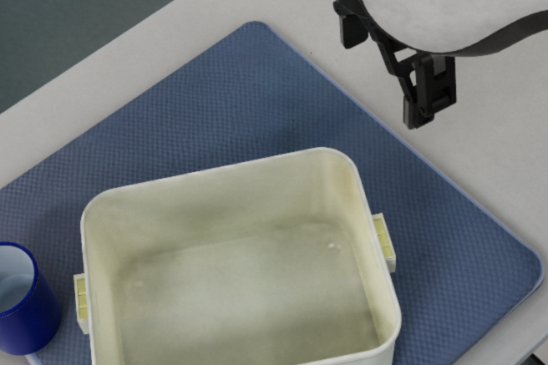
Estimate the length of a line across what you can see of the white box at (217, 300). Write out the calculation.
True span: about 26.1 cm
Edge pixels: (81, 328), (395, 264)
Span in the image = sqrt((395 - 81)^2 + (328 - 264)^2) = 320 px
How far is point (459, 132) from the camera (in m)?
1.07
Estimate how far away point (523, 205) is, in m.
1.00
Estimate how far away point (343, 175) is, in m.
0.92
